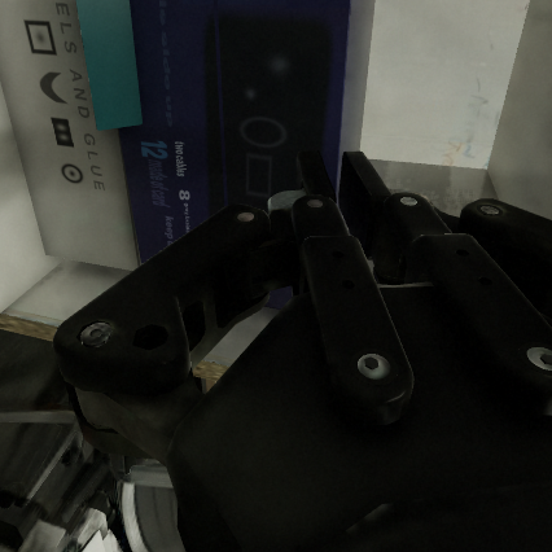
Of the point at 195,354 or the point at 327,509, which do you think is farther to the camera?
the point at 195,354

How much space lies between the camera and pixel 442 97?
1.12 metres

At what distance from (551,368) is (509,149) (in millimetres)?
335

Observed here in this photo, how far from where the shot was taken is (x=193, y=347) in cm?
10.1

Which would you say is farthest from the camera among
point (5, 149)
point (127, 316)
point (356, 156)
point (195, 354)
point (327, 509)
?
point (5, 149)

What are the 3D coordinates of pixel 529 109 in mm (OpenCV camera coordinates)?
(176, -117, 312)

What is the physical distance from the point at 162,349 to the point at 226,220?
0.04 m

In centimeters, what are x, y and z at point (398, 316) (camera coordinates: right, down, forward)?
(2.2, 0.7, 8.6)

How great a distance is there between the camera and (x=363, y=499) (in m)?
0.06

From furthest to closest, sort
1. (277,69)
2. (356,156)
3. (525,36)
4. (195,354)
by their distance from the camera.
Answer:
(525,36) → (277,69) → (356,156) → (195,354)

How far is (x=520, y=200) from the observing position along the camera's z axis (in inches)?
12.30

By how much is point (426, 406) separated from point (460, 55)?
120.2 centimetres

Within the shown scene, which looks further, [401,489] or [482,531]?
[401,489]

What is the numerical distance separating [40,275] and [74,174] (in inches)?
3.01

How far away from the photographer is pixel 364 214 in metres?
0.13

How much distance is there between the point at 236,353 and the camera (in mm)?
226

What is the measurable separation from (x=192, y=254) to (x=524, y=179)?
289 mm

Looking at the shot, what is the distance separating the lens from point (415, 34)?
104.8 cm

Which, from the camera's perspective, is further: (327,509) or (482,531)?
(327,509)

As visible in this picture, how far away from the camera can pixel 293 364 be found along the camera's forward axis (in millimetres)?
76

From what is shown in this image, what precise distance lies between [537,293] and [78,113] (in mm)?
208

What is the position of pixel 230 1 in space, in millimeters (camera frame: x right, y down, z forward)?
(-18, -105, 160)

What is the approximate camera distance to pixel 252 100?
0.593ft
